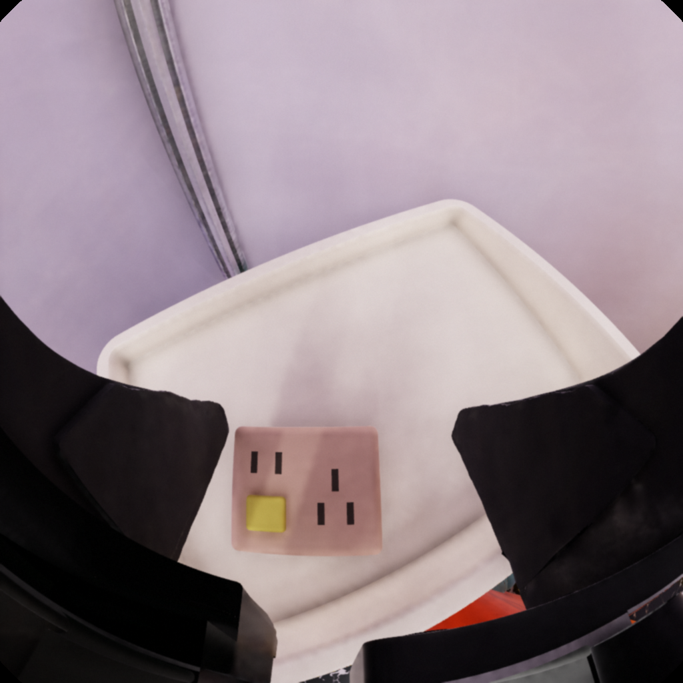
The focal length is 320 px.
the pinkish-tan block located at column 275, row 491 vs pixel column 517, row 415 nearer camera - pixel column 517, row 415
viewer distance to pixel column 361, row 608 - 95 mm
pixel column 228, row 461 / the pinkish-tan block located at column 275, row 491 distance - 56 mm
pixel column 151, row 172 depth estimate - 225 mm
